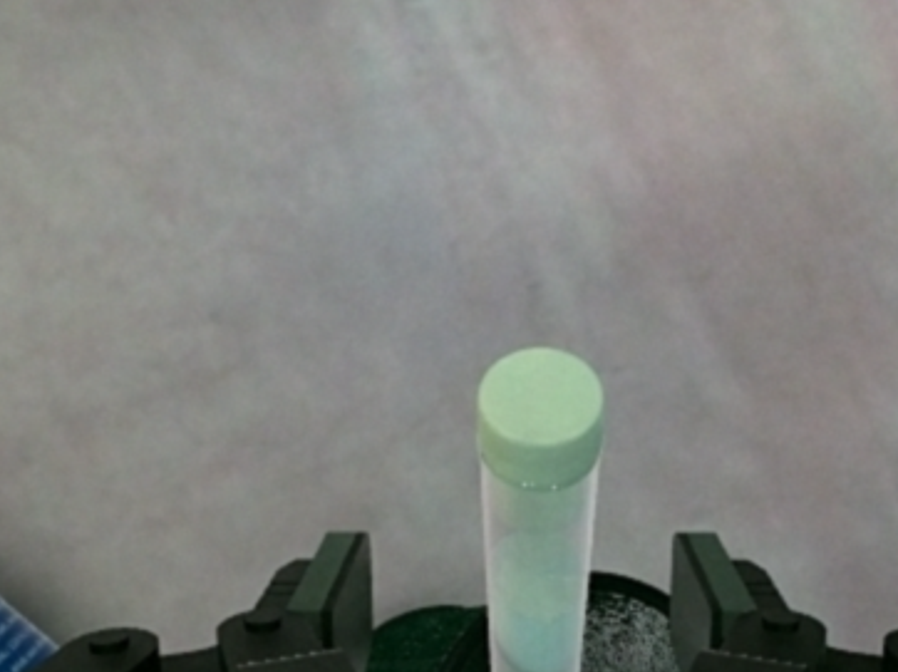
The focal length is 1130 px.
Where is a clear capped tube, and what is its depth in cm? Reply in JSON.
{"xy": [554, 571], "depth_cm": 20.4}
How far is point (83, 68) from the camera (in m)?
0.341
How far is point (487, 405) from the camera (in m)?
0.177
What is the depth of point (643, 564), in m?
0.386
